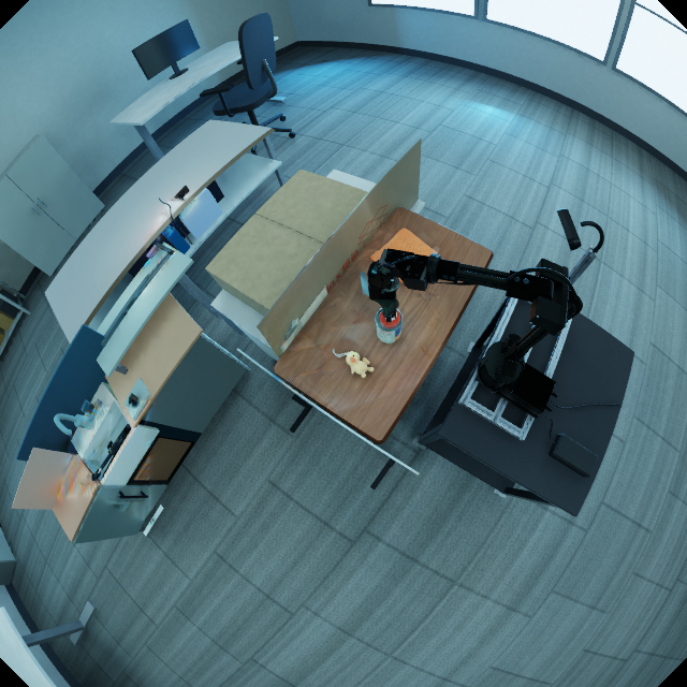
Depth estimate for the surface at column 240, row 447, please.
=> 1.45 m
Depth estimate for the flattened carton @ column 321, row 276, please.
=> 0.79 m
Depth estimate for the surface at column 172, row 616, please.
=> 1.13 m
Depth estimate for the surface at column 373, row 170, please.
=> 1.98 m
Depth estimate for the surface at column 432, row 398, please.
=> 1.41 m
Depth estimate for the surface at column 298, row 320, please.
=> 0.81 m
